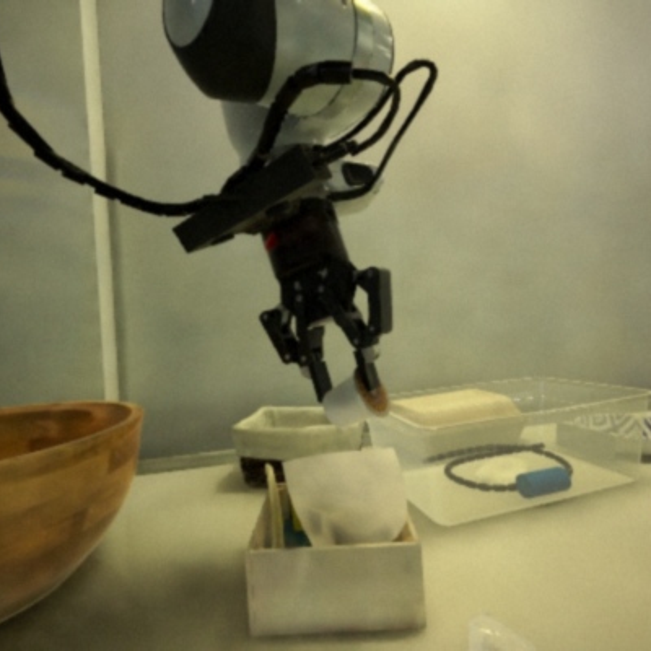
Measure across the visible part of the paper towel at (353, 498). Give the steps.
Real size ~ 10.5 cm
Endpoints: (293, 505), (406, 492)
Apparent size = sqrt((406 - 293)**2 + (505 - 492)**2) = 114 px
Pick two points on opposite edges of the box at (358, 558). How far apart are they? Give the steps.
Real size ~ 13.1 cm
Endpoints: (245, 564), (421, 556)
Apparent size = sqrt((421 - 245)**2 + (564 - 556)**2) = 176 px
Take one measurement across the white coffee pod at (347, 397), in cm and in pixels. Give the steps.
Real size ~ 6.1 cm
Endpoints: (322, 404), (385, 388)
Apparent size = sqrt((385 - 322)**2 + (404 - 388)**2) = 65 px
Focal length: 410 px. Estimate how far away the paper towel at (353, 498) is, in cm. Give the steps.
Distance from the camera = focal length * real size / apparent size = 410 * 10.5 / 114 = 37.8 cm
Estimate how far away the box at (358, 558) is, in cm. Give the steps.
Distance from the camera = focal length * real size / apparent size = 410 * 13.1 / 176 = 30.5 cm
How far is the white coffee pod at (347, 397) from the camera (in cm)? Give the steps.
Distance from the camera = focal length * real size / apparent size = 410 * 6.1 / 65 = 38.5 cm
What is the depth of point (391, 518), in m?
0.35
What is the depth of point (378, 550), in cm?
30.1
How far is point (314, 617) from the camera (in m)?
0.30
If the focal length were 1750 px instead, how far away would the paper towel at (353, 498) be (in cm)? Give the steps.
Distance from the camera = focal length * real size / apparent size = 1750 * 10.5 / 114 = 161.2 cm
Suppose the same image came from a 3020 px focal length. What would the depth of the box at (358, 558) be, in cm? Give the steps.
Distance from the camera = focal length * real size / apparent size = 3020 * 13.1 / 176 = 224.8 cm
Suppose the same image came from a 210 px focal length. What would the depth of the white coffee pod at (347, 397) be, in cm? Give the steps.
Distance from the camera = focal length * real size / apparent size = 210 * 6.1 / 65 = 19.7 cm
